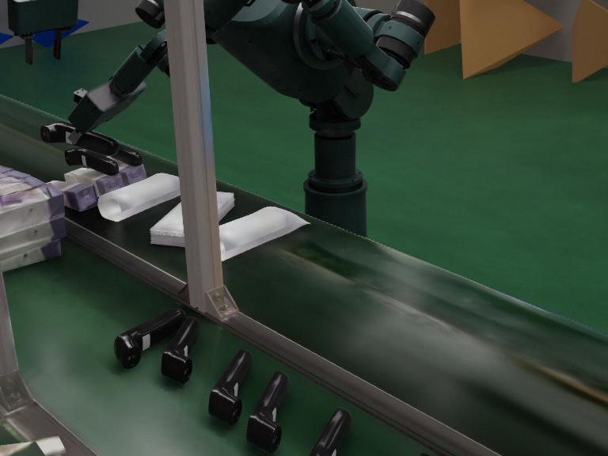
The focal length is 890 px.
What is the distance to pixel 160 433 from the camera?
1.151 metres

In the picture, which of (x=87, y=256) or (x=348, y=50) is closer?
(x=348, y=50)

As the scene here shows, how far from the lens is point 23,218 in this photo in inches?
62.05

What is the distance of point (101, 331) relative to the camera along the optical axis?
1.401 m

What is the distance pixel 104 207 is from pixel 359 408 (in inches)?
33.63

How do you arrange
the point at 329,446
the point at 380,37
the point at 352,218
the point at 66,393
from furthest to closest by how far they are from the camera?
the point at 352,218, the point at 380,37, the point at 66,393, the point at 329,446

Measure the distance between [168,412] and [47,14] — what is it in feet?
3.568

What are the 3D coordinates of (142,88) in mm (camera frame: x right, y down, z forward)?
(-306, -264, 1685)

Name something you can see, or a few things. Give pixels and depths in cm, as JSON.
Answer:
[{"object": "product box", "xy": [32, 209], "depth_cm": 157.9}, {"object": "white sleeve", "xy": [138, 192], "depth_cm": 182.6}]

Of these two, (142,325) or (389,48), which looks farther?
(389,48)

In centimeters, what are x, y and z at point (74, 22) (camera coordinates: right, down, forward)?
(-51.2, -45.9, 199.2)

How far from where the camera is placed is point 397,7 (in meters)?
1.631

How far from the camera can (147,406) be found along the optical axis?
1.208 metres

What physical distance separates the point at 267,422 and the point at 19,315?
21.96 inches

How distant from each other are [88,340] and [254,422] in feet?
1.278

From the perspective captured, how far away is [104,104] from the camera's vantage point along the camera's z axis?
1.593 meters

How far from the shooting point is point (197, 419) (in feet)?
3.865

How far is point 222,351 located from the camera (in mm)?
1335
